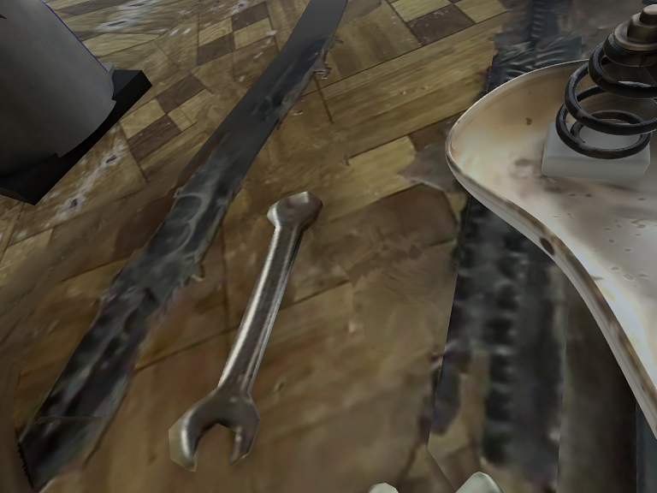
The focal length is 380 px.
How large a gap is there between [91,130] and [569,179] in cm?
38.5

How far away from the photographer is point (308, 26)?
0.376 m

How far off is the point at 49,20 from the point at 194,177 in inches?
8.59

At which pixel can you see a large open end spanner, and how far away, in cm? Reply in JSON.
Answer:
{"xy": [239, 383], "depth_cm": 18.2}

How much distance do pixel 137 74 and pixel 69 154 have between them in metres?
0.108

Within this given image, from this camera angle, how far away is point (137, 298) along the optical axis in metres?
0.233

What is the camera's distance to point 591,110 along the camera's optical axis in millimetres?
194

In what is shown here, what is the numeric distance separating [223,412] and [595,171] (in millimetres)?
212

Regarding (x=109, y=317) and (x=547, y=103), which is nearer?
(x=547, y=103)

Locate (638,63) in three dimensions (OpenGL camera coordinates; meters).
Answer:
(0.109, 0.064, -0.132)

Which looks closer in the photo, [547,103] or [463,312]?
[463,312]

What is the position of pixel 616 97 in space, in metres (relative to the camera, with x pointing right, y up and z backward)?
(0.143, 0.074, -0.187)

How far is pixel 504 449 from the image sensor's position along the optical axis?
140 millimetres

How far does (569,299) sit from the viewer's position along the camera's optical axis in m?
0.163

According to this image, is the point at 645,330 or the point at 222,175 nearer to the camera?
the point at 645,330

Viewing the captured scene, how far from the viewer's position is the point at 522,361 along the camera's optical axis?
155 millimetres

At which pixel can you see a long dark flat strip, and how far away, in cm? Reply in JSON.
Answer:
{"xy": [88, 381], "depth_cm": 20.8}

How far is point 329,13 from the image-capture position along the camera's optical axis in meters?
0.381

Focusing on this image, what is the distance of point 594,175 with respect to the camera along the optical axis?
0.604ft
